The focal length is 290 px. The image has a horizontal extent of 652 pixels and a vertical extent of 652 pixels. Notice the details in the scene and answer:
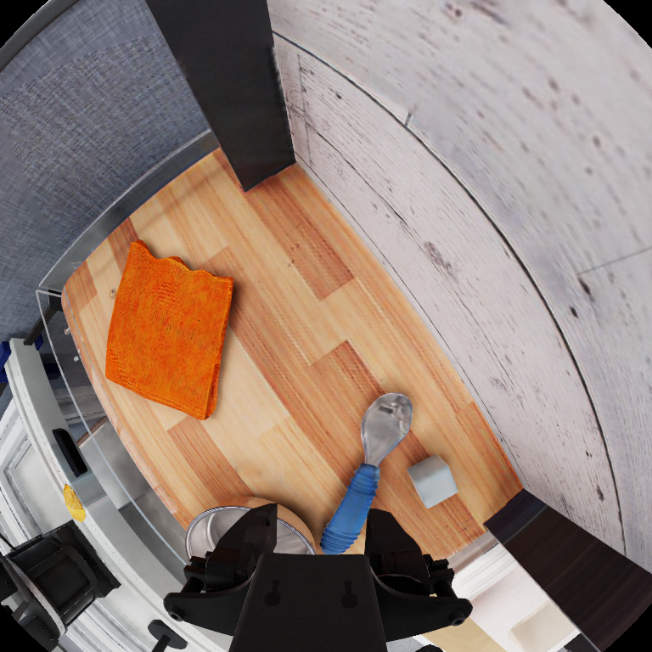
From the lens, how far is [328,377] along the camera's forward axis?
0.635 ft

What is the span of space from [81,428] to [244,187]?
883 millimetres

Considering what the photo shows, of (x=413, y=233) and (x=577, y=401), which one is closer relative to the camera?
(x=577, y=401)

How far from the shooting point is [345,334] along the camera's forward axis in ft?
0.64

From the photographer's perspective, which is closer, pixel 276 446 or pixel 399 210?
pixel 399 210

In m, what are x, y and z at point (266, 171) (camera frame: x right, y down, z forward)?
(-0.045, -0.117, 0.200)

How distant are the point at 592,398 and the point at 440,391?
124mm

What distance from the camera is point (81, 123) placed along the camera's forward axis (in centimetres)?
12.1

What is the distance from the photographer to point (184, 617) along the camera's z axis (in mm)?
56

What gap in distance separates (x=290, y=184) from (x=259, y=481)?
222 mm

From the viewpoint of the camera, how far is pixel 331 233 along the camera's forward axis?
0.20 metres

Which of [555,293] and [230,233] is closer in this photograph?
[555,293]

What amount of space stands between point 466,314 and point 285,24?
0.523ft

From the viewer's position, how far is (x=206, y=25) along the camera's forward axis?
0.222ft

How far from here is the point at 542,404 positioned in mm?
104

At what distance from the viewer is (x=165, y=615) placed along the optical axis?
175 mm

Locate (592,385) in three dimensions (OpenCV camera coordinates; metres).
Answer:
(0.088, 0.019, 0.067)
